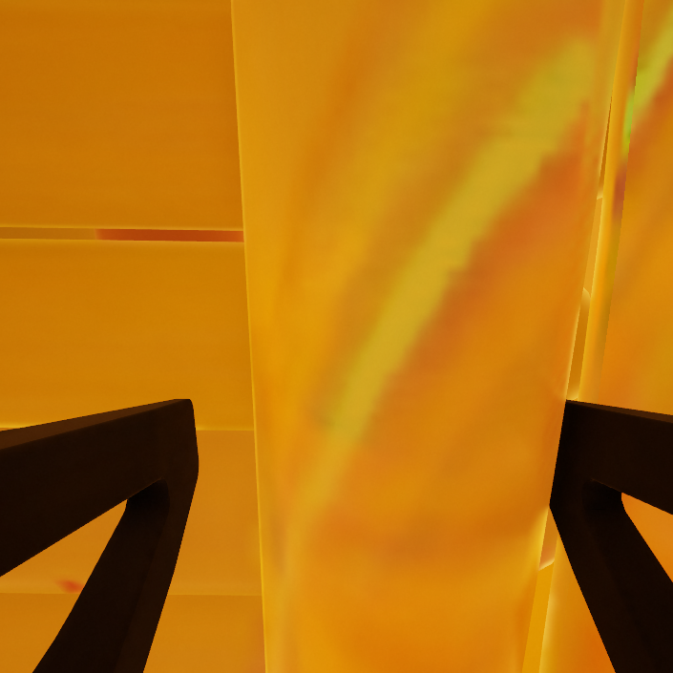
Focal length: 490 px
Which sits further from the lens, the spot at pixel 648,514 or the spot at pixel 171,397?
Answer: spot at pixel 171,397
Can you estimate how far the spot at pixel 339,325 is from the spot at pixel 133,540 (centimetres)?
Answer: 4.1
distance the spot at pixel 666,301 and the spot at pixel 648,514
(in centimetres)
Answer: 3.3
Distance of the spot at pixel 157,244 from the lens (centimetres)?
Answer: 12.5
From this vantage point, how far off is the spot at pixel 468,525 (centimetres)?
Answer: 6.4
Please give distance of the spot at pixel 468,525 from the spot at pixel 171,397. (in centimetres)
Answer: 7.7
